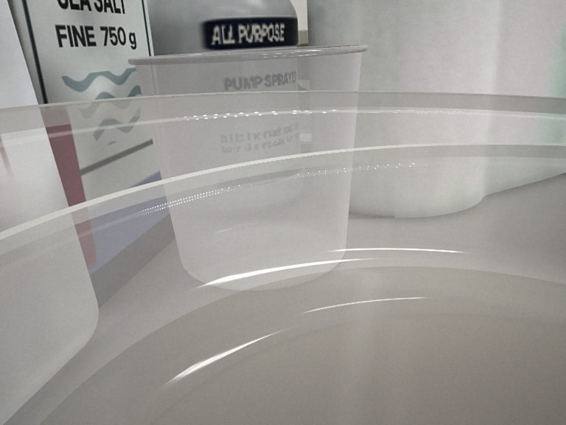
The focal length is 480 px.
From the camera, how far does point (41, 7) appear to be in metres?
0.165

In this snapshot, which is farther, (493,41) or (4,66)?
(493,41)

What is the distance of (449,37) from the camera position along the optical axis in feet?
0.824

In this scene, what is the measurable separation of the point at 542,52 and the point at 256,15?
0.182 meters

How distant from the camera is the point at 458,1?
247mm

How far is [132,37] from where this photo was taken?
0.222 m

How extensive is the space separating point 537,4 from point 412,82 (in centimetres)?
10.6

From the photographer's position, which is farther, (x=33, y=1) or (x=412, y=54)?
(x=412, y=54)

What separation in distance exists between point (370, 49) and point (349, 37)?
1.4 centimetres

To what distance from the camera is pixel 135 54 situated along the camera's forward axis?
225mm

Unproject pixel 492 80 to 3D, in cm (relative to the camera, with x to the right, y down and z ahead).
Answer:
(12.4, -7.8, 28.4)

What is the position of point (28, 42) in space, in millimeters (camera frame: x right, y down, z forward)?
(-84, -56, 159)

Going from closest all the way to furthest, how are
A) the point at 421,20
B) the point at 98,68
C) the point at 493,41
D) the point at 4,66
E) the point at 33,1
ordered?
the point at 4,66 → the point at 33,1 → the point at 98,68 → the point at 421,20 → the point at 493,41

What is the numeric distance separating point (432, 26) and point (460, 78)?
1.29 inches

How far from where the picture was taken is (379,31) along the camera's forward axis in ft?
0.831

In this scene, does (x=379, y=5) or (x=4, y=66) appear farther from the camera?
(x=379, y=5)

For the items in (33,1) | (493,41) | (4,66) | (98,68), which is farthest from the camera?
(493,41)

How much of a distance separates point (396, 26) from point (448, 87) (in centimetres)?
4.4

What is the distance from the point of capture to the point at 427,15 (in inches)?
9.69

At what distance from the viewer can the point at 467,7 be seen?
0.249m

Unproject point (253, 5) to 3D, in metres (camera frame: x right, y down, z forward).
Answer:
(-0.017, -0.115, 0.267)

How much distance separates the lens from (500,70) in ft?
0.951

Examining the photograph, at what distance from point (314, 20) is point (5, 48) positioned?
0.611ft
